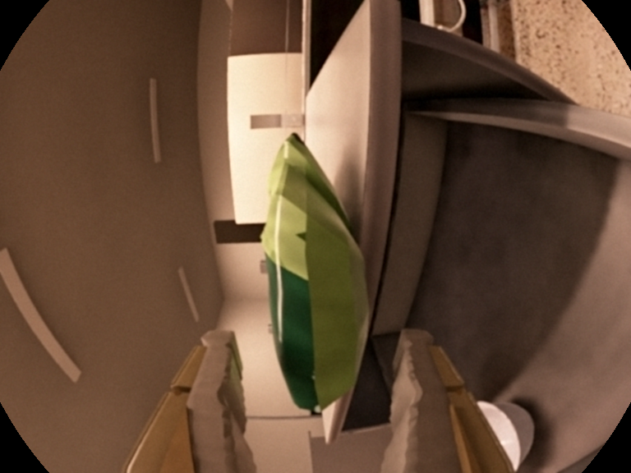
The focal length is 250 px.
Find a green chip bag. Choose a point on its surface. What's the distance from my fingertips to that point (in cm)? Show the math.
Where the fingertips would meet: at (318, 348), depth ≈ 11.3 cm
Green chip bag: at (332, 303), depth ≈ 10.5 cm
Ahead = object depth − fingertip depth = 10.5 − 11.3 = -0.8 cm
Right of the fingertips ≈ 0.6 cm
Down from the fingertips ≈ -2.6 cm
Straight-line distance = √(ahead² + right² + down²) = √((-0.8)² + 0.6² + (-2.6)²) = 2.8 cm
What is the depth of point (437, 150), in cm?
37.8
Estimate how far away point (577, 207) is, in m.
0.14
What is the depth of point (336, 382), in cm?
10.1
